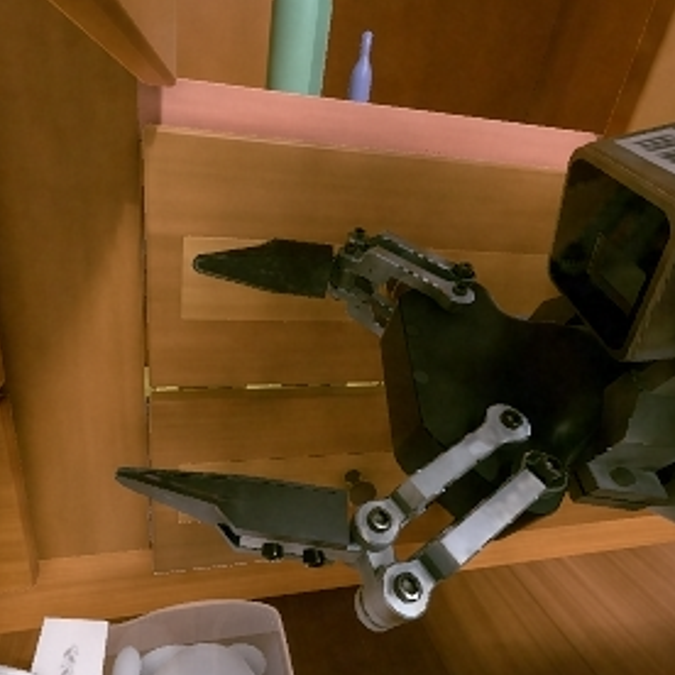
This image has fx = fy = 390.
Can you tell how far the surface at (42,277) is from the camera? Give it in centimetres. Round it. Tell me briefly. The surface at (42,277) has a depth from the camera of 24cm.
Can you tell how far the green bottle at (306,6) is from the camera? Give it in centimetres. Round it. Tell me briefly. The green bottle at (306,6) has a depth from the camera of 37cm.
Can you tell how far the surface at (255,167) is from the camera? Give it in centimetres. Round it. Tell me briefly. The surface at (255,167) has a depth from the camera of 25cm.
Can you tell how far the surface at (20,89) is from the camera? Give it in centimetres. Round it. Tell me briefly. The surface at (20,89) has a depth from the camera of 19cm.
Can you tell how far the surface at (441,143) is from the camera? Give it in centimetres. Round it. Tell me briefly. The surface at (441,143) has a depth from the camera of 32cm.
